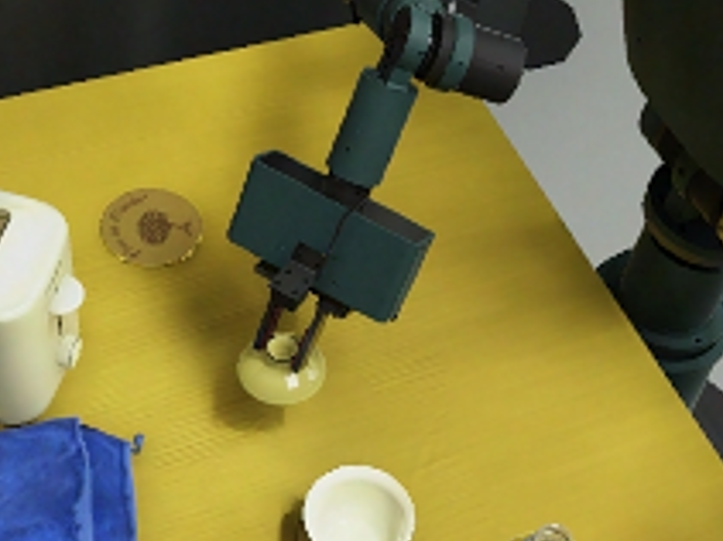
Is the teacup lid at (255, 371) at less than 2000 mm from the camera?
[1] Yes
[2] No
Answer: 1
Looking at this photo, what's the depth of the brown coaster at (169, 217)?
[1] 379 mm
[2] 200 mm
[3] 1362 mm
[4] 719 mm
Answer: 3
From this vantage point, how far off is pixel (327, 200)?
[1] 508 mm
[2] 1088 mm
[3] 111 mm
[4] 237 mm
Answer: 2
